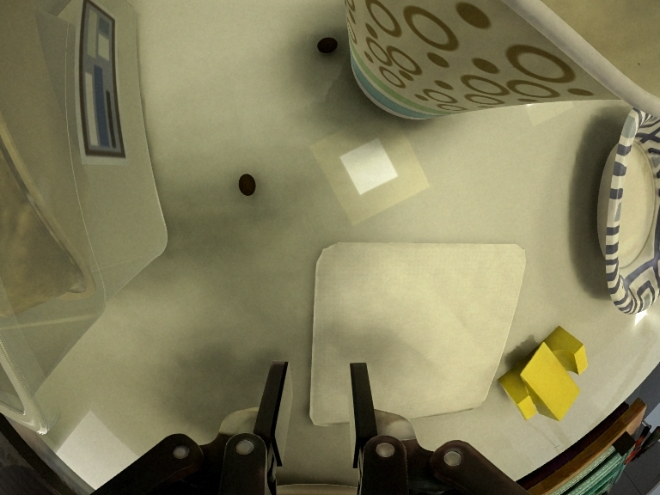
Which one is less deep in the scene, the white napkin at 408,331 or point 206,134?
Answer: Point 206,134
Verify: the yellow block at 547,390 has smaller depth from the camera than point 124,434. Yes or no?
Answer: Yes
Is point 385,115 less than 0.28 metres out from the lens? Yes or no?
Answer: Yes
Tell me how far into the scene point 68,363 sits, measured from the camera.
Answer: 17.0 centimetres
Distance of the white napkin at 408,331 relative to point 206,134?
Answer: 15.1 centimetres
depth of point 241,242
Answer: 14.0 centimetres
